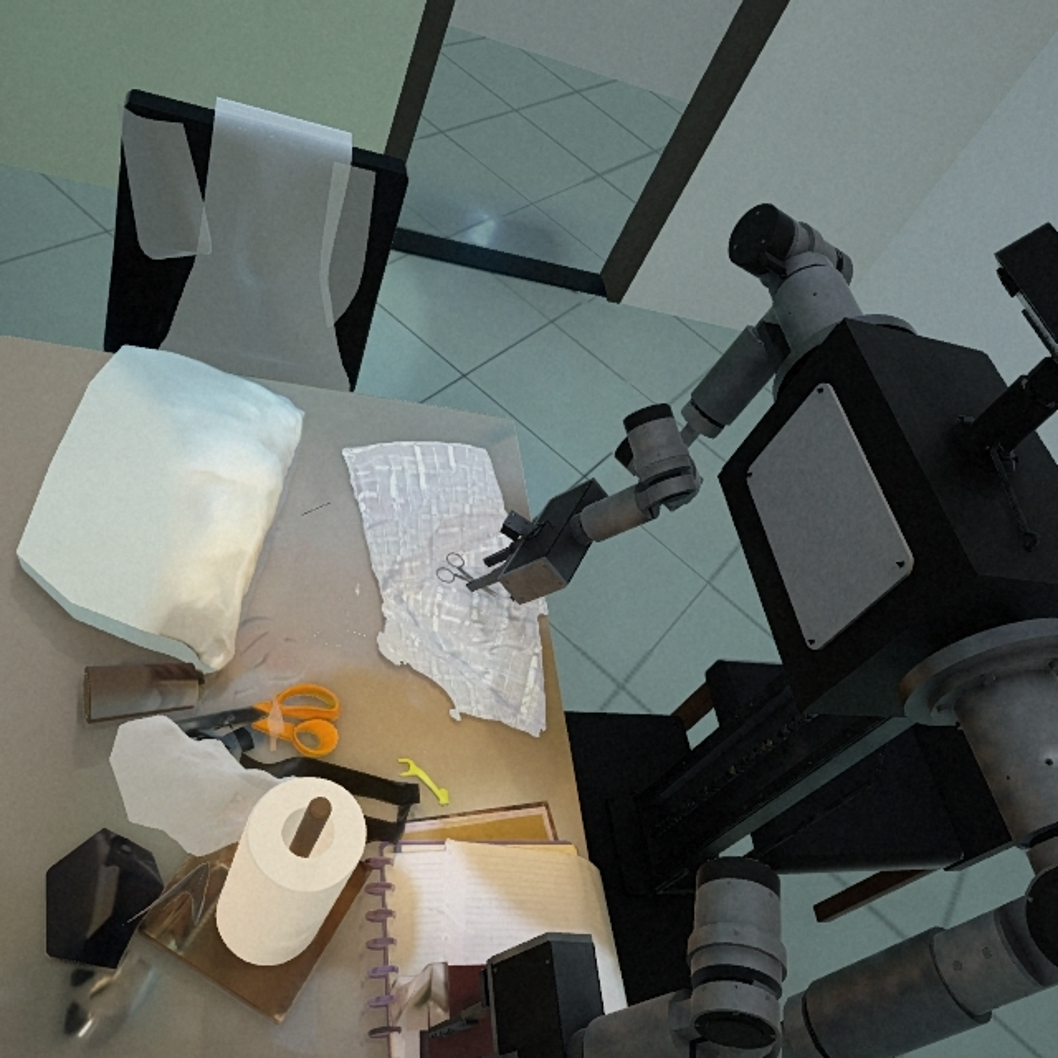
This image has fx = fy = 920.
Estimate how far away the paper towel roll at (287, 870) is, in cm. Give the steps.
Actual span ≈ 9.1 cm
Opposite edges: (238, 846), (338, 896)
Span in the image = √((338 - 238)² + (896 - 846)²) = 112 px
Depth = focal length × actual span / span in the image = 920 × 9.1 / 112 = 74.8 cm
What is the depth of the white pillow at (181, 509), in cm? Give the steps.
Actual span ≈ 24.9 cm
Opposite edges: (53, 458), (262, 541)
Span in the image = √((262 - 53)² + (541 - 458)²) = 225 px
Depth = focal length × actual span / span in the image = 920 × 24.9 / 225 = 101.8 cm
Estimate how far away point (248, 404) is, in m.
1.14
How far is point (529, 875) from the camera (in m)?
0.98
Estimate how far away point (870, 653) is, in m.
0.77
